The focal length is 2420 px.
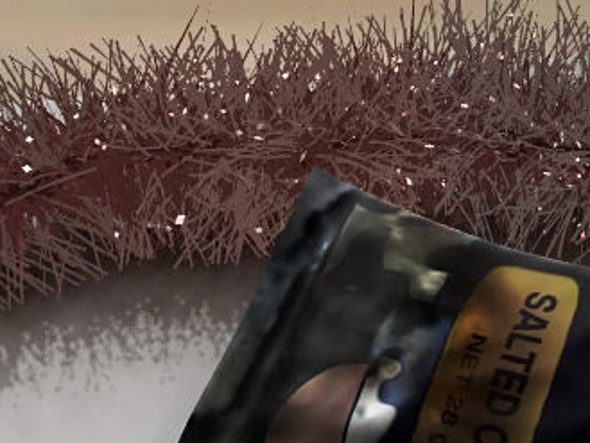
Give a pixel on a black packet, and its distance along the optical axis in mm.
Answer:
(425, 381), 677 mm

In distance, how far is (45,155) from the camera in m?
0.81

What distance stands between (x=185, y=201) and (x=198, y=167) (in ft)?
0.04

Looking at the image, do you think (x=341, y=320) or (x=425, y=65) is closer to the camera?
(x=341, y=320)

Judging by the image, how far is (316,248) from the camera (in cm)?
73.1

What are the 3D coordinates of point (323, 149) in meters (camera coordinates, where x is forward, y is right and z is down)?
(0.817, 0.010, -0.024)

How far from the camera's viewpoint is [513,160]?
81.4 cm

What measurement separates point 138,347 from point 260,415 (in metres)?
0.10

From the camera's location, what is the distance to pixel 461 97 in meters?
0.80

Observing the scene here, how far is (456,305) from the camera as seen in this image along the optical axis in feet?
2.26

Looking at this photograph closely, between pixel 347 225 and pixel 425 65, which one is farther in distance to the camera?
pixel 425 65

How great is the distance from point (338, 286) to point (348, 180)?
11.3 cm

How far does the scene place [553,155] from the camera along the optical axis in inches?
31.40

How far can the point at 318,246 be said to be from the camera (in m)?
0.73

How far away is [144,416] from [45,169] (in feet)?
0.34

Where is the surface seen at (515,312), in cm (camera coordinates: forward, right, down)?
(68.9, 6.3, 2.6)

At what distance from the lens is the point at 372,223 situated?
0.72 meters

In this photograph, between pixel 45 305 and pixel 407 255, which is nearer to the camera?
pixel 407 255
